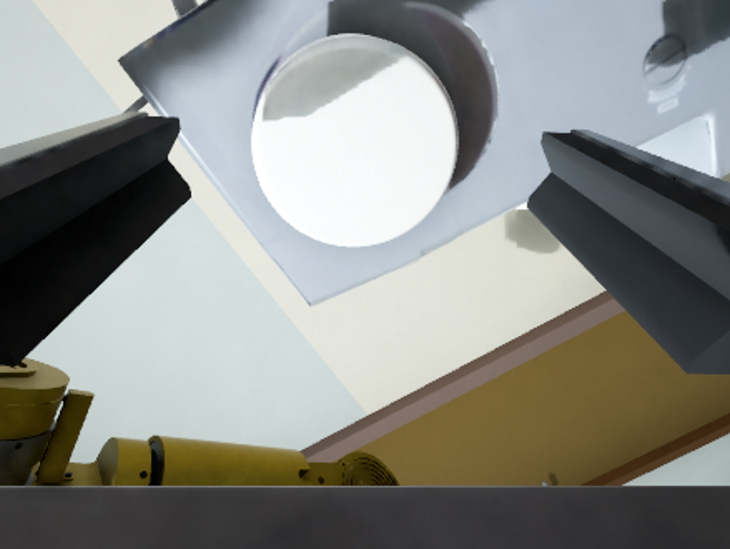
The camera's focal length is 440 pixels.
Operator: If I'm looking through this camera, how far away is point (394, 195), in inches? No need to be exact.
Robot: Somewhere near 6 inches.
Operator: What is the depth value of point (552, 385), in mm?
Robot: Maybe 1373 millimetres.
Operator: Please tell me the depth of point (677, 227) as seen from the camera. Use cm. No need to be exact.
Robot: Its depth is about 6 centimetres.
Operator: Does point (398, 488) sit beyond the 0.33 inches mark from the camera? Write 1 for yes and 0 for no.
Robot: 1
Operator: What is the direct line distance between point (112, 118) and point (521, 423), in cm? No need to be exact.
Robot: Straight line: 155 centimetres.
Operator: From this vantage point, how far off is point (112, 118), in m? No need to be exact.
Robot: About 0.10 metres from the camera.
